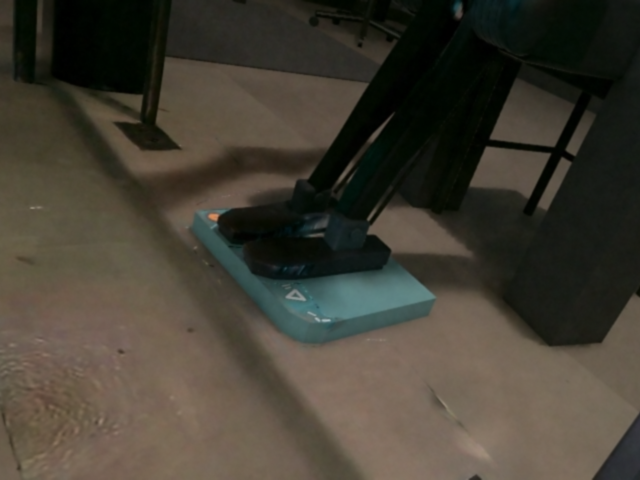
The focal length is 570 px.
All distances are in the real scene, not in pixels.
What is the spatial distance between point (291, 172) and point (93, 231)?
548 mm

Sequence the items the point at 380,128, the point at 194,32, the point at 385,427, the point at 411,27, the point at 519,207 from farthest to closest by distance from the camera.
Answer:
the point at 194,32 → the point at 380,128 → the point at 519,207 → the point at 411,27 → the point at 385,427

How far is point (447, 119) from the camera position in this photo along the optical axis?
35.47 inches

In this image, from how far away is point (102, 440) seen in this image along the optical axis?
606 millimetres

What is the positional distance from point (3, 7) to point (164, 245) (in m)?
1.45

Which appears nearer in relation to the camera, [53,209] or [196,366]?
[196,366]

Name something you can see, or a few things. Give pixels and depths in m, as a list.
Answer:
- teal slab (293, 314): 0.820 m

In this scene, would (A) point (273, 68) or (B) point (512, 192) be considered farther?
(A) point (273, 68)

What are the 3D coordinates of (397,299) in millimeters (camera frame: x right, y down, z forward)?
(126, 97, 929)

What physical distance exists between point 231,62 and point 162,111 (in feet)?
2.25

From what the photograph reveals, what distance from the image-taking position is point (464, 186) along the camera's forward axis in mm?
1407

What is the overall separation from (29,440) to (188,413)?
162 millimetres

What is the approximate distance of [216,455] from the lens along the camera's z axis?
626 mm

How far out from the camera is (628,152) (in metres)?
0.88

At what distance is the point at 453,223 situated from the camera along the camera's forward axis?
1372 millimetres

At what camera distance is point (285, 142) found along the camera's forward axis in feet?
5.04

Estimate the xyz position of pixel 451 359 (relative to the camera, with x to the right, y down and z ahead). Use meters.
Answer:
(0.207, 0.188, 0.893)

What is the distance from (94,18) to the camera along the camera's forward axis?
1.40 metres
